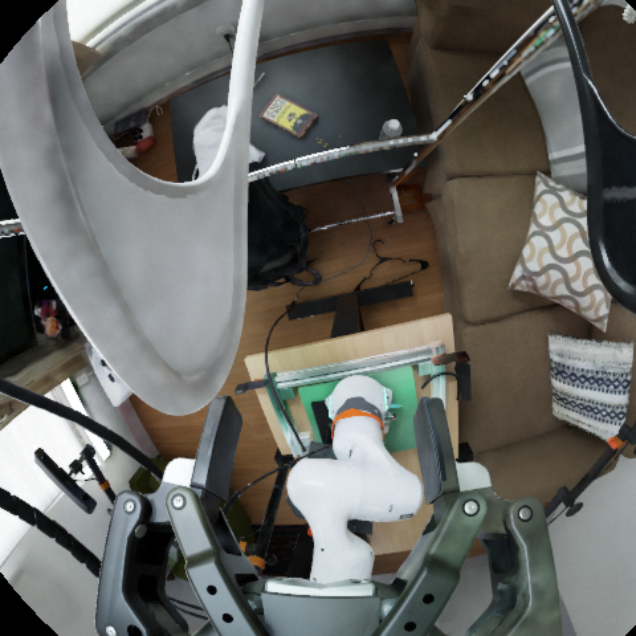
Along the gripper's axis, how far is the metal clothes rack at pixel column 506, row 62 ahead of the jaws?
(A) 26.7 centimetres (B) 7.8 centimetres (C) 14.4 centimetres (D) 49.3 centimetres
A

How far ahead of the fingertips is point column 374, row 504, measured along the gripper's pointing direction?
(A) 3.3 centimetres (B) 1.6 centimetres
A

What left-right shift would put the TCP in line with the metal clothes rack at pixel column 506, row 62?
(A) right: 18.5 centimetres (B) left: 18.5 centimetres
A

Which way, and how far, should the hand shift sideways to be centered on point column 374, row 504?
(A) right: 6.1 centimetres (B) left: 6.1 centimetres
A

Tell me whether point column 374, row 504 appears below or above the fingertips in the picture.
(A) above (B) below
B

